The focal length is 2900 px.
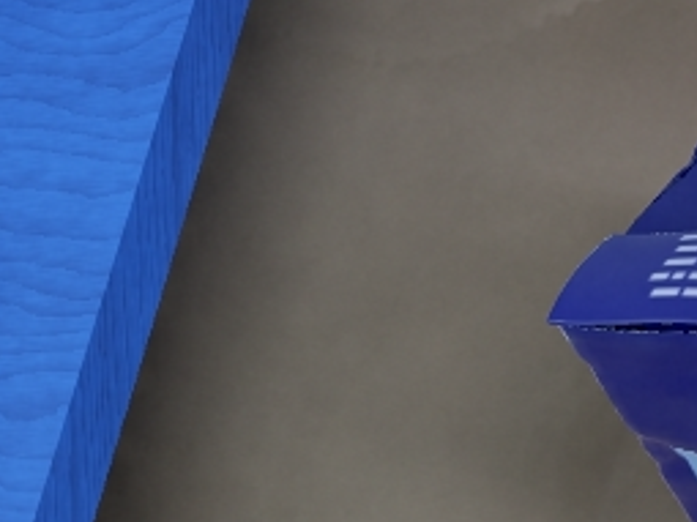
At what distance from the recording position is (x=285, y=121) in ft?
2.363

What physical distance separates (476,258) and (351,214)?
0.038 m

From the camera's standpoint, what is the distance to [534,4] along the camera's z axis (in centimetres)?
70.8

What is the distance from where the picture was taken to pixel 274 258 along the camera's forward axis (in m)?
0.700

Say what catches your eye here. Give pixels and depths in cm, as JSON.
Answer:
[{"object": "board", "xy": [83, 121], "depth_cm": 60.4}]

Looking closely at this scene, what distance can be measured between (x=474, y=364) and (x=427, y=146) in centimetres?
6.4

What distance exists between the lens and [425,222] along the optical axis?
2.254ft

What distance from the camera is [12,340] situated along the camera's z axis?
22.90 inches

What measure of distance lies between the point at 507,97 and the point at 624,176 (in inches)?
1.62

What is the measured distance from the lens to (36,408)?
0.570 metres

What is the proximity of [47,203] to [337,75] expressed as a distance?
0.142m

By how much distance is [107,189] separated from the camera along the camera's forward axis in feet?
1.942

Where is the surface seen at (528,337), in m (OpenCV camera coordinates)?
(0.041, 0.017, 0.659)

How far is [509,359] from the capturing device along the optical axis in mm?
658

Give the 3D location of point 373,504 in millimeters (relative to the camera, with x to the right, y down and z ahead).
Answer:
(6, 55, 652)
